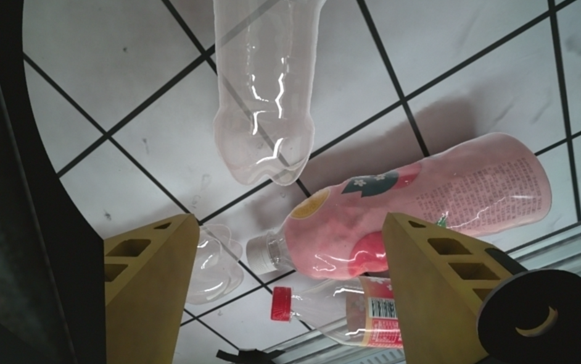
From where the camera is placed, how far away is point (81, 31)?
6.45 inches

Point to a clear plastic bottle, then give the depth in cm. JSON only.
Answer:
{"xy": [274, 21], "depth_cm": 11.1}

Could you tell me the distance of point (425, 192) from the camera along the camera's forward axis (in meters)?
0.160

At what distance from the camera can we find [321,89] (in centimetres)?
18.0

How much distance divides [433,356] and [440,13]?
18.6cm

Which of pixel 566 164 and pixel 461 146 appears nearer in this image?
pixel 461 146

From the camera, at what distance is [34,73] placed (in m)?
0.176

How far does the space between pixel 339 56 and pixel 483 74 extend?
0.103m

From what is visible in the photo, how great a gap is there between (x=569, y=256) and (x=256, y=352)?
0.383m

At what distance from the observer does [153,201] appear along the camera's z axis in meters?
0.224

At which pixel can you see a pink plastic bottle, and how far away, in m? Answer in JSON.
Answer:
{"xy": [465, 174], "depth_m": 0.151}

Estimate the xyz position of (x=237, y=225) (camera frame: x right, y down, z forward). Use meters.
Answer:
(-0.049, 0.040, 0.236)

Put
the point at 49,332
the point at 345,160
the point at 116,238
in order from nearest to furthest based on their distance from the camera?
the point at 49,332, the point at 116,238, the point at 345,160

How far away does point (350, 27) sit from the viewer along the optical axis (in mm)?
162

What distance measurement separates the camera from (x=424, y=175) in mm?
165

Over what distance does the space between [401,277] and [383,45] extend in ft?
0.481

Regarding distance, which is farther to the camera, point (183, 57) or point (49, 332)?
point (183, 57)

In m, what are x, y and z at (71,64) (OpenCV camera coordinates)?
(-0.147, -0.078, 0.173)

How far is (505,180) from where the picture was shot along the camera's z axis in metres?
0.144
